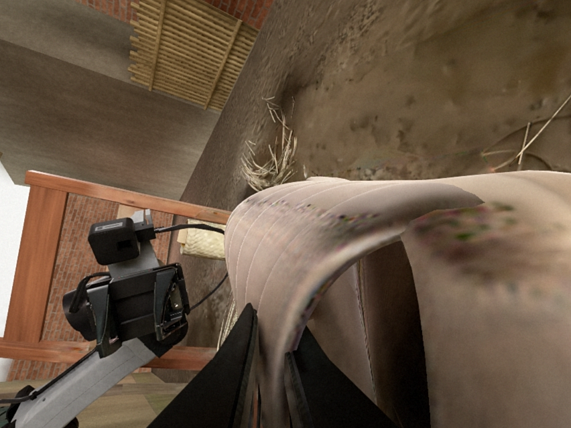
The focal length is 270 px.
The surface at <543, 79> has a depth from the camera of 60 centimeters.
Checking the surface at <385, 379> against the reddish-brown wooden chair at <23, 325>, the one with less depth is the surface at <385, 379>.
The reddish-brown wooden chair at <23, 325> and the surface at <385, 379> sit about 76 centimeters from each other.
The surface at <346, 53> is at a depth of 119 centimeters.
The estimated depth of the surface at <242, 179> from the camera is 203 centimeters.
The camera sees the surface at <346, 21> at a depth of 124 centimeters.
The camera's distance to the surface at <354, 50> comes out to 115 centimeters.
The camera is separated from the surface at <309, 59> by 148 centimeters.
